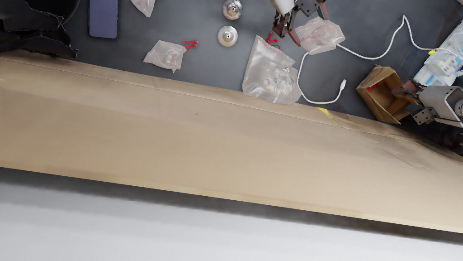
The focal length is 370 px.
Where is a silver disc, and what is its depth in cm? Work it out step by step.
Position in the image: (223, 34)
Edge pixels: (227, 25), (227, 46)
Span in the image = 46 - 25 = 21 px
Real span: about 5.2 cm
Depth = focal length * real span / span in the image = 370 * 5.2 / 21 = 91.6 cm
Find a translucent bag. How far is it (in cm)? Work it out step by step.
Position in the image: (328, 33)
Edge pixels: (301, 45), (339, 26)
Span in the image = sqrt((339 - 301)^2 + (45 - 26)^2) = 42 px
Real span: about 8.1 cm
Depth = focal length * real span / span in the image = 370 * 8.1 / 42 = 71.4 cm
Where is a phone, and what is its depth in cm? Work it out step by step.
Position in the image: (108, 20)
Edge pixels: (88, 19), (118, 19)
Span in the image = 118 - 88 = 30 px
Real span: about 7.1 cm
Depth = focal length * real span / span in the image = 370 * 7.1 / 30 = 87.6 cm
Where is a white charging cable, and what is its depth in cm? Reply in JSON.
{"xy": [432, 52], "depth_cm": 97.7}
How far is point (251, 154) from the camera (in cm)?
49.6
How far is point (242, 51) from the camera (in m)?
0.988
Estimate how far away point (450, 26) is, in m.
1.076
